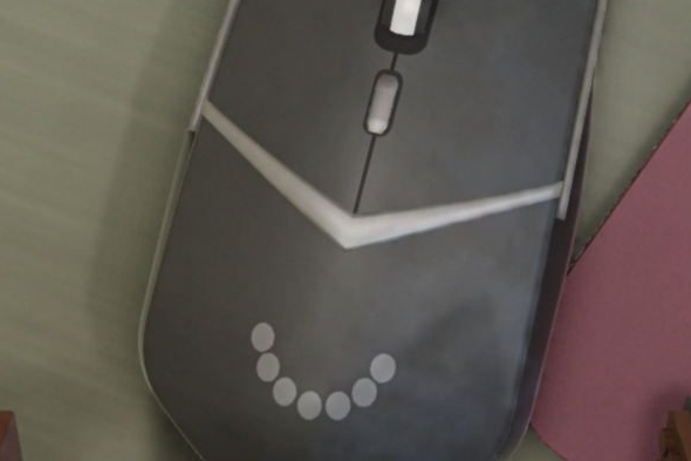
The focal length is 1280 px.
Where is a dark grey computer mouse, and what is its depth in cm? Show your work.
Pixel: (358, 176)
Edge pixels: (177, 166), (570, 259)
Apparent span = √((570 − 177)² + (259 − 166)²) = 404 px
Physical span ≈ 6.0 cm
Distance = focal length × physical span / apparent span = 1280 × 6.0 / 404 = 19.0 cm
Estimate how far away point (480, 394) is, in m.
0.186
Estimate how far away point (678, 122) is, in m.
0.202
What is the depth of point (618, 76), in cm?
20.7
